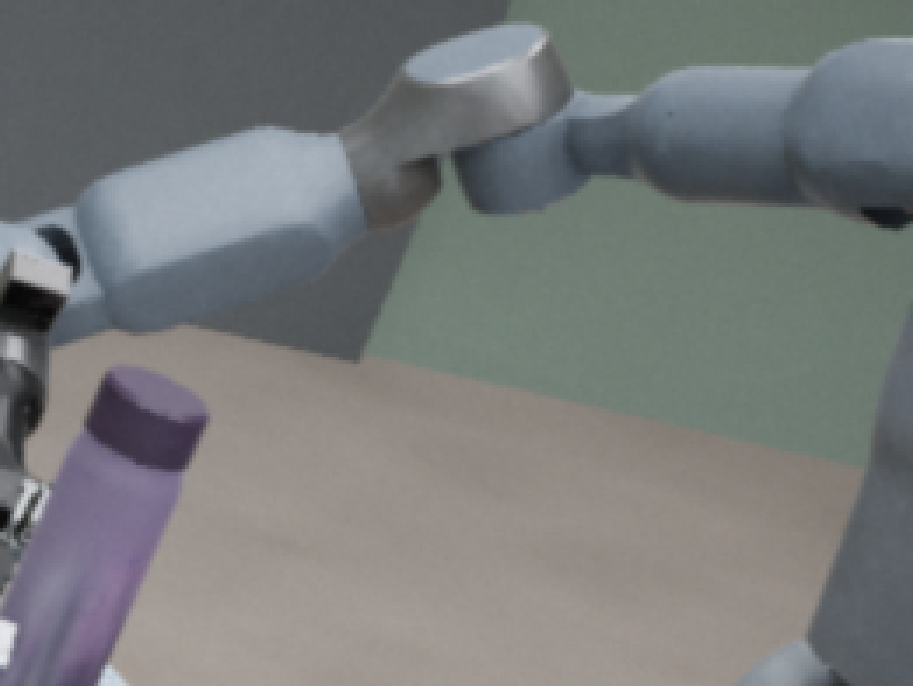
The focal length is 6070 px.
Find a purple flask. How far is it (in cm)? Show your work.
Pixel: (96, 565)
Edges: (10, 581), (122, 629)
Size in pixels = √((122 − 10)² + (629 − 581)²) = 122 px
Physical size ≈ 7.3 cm
Distance from the camera = focal length × physical size / size in pixels = 6070 × 7.3 / 122 = 363.2 cm
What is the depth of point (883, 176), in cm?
374.3
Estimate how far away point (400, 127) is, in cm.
398.5
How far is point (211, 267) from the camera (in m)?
3.987
